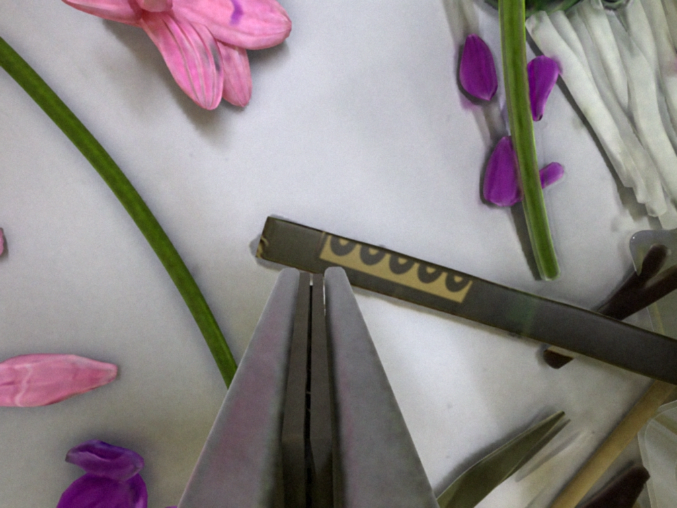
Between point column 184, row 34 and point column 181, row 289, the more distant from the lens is point column 181, row 289.
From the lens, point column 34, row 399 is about 16.6 centimetres away.
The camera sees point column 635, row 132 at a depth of 17.4 centimetres.
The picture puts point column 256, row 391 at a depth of 4.4 centimetres.
